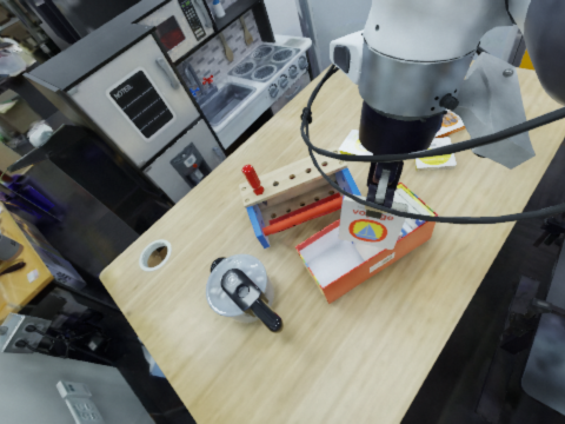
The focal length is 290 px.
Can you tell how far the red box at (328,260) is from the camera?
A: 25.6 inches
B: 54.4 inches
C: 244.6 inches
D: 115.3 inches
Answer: A
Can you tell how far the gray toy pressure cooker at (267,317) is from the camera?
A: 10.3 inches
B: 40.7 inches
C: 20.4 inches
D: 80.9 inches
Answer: C
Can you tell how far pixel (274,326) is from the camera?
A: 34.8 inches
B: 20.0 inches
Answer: B
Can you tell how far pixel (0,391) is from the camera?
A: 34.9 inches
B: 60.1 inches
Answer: A
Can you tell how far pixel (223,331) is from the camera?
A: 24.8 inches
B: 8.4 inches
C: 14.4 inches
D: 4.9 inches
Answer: A
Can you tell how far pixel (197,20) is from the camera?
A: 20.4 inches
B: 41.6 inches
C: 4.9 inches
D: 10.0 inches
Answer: B
